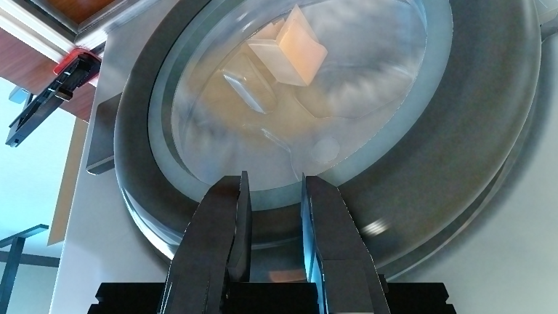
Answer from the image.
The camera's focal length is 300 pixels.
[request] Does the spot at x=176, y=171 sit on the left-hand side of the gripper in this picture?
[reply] yes
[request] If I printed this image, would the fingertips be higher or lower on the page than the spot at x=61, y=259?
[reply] In the image, the fingertips appear higher than the spot at x=61, y=259.
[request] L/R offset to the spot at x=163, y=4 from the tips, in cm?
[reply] 12 cm left or so.
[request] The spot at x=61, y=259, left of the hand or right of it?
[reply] Left, that's it.
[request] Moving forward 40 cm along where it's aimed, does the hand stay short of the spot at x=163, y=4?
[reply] no
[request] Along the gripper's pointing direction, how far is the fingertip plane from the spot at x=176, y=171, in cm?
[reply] 5 cm from the fingertips.
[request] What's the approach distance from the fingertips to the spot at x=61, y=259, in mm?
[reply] Approx. 39 mm.
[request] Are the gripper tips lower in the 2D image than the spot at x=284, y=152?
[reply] Yes.
